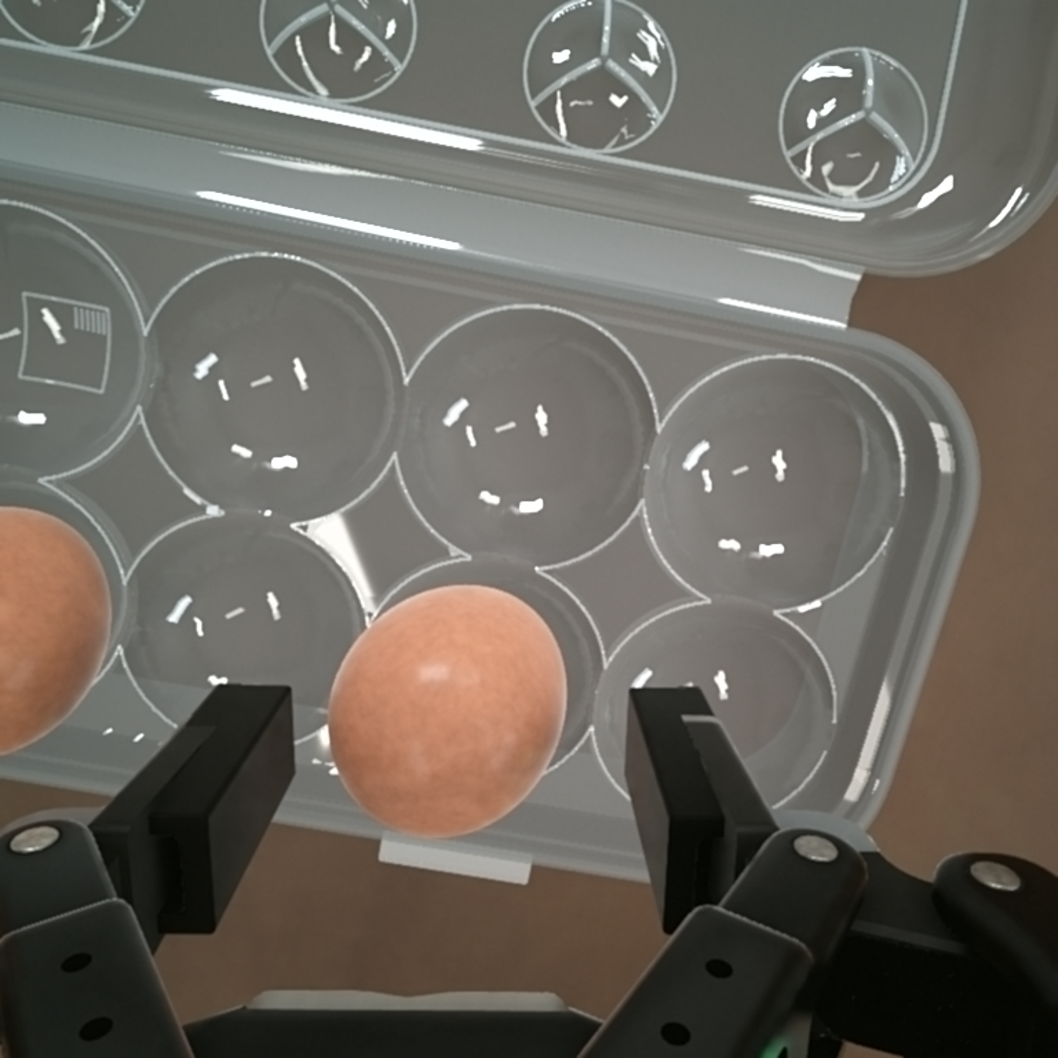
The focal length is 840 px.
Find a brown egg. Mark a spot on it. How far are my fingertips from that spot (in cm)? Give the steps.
Where the fingertips would meet: at (463, 710), depth: about 16.6 cm
Brown egg: at (452, 660), depth: about 13.4 cm
Ahead = object depth - fingertip depth = 13.4 - 16.6 = -3.2 cm
Right of the fingertips: about 0.1 cm
Down from the fingertips: about -1.5 cm
Straight-line distance = sqrt(ahead^2 + right^2 + down^2) = sqrt((-3.2)^2 + 0.1^2 + (-1.5)^2) = 3.5 cm
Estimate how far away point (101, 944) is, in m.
0.077
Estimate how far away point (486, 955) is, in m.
0.209
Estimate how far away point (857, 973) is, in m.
0.095
